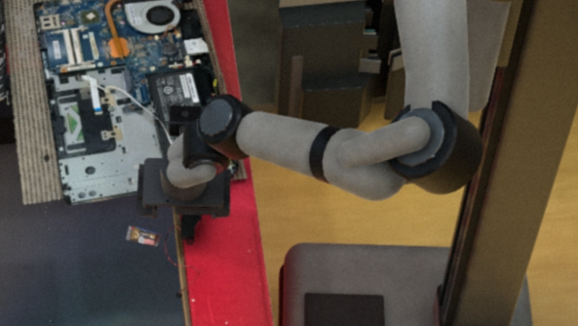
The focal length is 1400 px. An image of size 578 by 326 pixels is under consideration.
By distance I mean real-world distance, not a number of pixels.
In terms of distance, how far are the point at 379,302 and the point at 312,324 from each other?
0.451 ft

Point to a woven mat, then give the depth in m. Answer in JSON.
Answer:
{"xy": [22, 95], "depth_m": 2.021}

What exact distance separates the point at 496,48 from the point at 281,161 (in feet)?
1.389

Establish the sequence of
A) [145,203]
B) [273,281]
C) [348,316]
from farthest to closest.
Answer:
[273,281] > [348,316] > [145,203]

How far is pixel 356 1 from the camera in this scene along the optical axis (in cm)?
292.1

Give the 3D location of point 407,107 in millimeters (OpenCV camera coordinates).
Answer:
(125, -58, 1467)

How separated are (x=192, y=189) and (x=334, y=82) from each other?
129.9 centimetres

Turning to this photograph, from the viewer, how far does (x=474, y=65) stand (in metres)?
1.863

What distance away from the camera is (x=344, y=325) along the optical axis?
258.4cm

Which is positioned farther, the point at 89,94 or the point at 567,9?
the point at 89,94

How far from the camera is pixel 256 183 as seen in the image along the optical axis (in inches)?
119.67

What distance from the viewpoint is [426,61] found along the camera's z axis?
57.83 inches

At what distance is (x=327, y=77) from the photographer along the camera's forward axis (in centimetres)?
300.7

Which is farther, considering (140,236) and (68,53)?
(68,53)

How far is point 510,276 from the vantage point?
7.593 ft

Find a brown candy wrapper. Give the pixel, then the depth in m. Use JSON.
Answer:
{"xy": [154, 239], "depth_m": 1.865}

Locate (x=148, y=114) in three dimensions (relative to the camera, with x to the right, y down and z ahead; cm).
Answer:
(-20.1, -6.9, 199.9)

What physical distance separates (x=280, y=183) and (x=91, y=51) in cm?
103.8

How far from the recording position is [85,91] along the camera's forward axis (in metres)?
2.025
